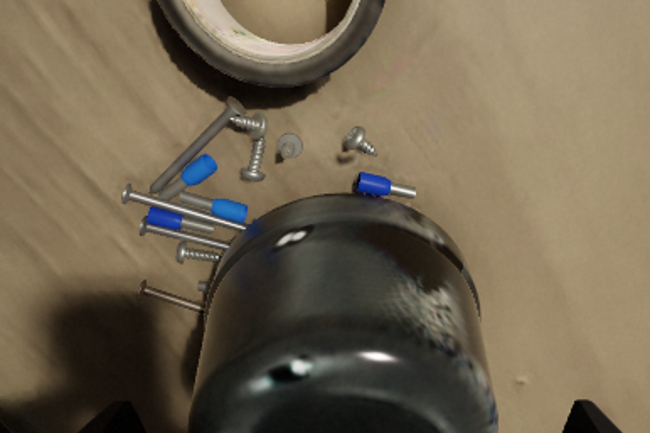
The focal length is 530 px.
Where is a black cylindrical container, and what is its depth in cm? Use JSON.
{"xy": [315, 310], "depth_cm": 9.6}
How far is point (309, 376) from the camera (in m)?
0.09
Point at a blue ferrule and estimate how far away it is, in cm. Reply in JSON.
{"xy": [187, 197], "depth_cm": 13.3}
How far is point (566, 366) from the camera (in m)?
0.16
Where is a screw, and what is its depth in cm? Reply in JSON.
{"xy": [213, 256], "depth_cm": 14.1}
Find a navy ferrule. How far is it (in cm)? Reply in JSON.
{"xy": [175, 219], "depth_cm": 13.4}
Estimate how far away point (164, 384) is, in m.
0.17
